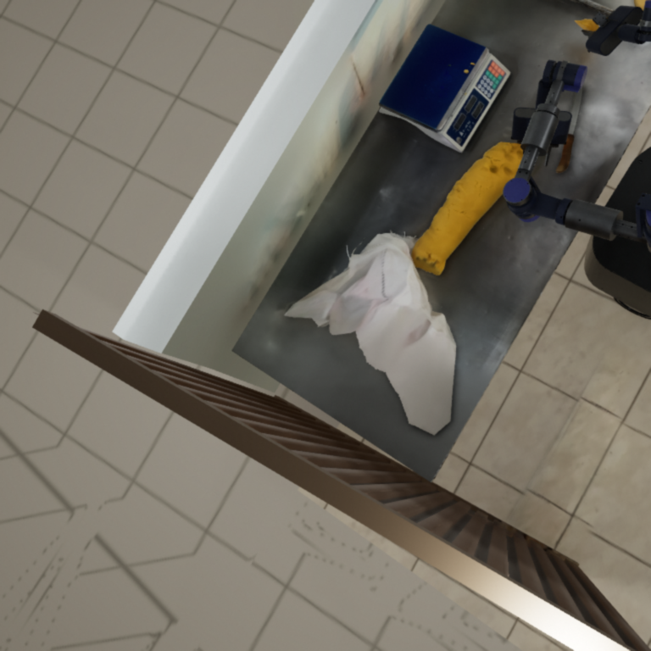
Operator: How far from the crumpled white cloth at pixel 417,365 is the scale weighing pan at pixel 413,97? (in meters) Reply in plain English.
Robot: My estimate is 0.88 m.
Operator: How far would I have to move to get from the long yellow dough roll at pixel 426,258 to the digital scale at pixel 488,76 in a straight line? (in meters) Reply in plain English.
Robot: About 0.64 m.
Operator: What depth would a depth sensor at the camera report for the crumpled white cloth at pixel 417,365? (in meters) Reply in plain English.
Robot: Around 2.21 m.
